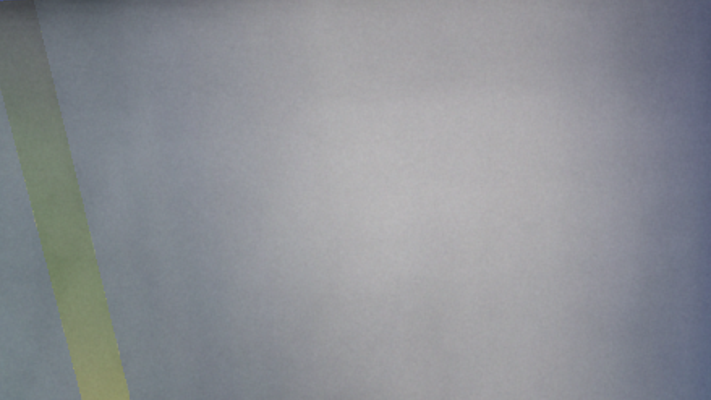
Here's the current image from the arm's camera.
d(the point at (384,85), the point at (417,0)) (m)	0.012
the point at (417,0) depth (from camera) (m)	0.132
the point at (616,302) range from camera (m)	0.145
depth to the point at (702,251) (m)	0.140
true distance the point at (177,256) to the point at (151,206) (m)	0.008
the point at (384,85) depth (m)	0.137
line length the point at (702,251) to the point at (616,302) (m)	0.014
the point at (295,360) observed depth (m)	0.157
